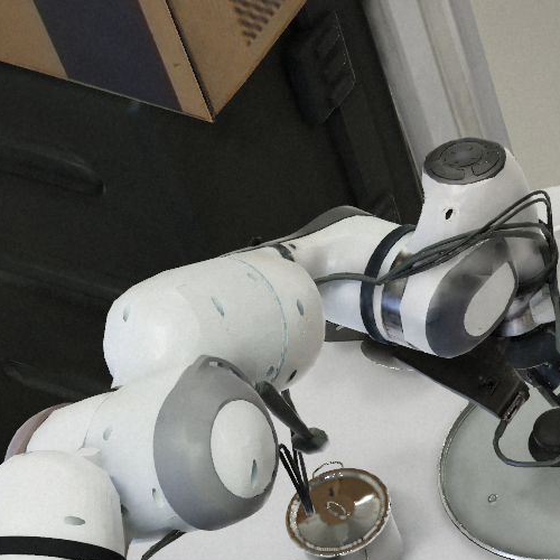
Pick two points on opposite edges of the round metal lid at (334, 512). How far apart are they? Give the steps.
Real size: about 9.9 cm
Endpoints: (287, 512), (389, 512)
Size in the image = 389 - 287 = 102 px
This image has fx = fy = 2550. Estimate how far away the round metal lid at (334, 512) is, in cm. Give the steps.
Depth = focal length * real size / size in the image = 2550 * 9.9 / 102 = 247.5 cm
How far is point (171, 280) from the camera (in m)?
1.85
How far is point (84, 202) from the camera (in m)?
2.80
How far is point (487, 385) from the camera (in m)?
2.16
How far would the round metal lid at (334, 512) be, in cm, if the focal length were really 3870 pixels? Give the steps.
Depth = focal length * real size / size in the image = 3870 * 9.9 / 102 = 375.6 cm
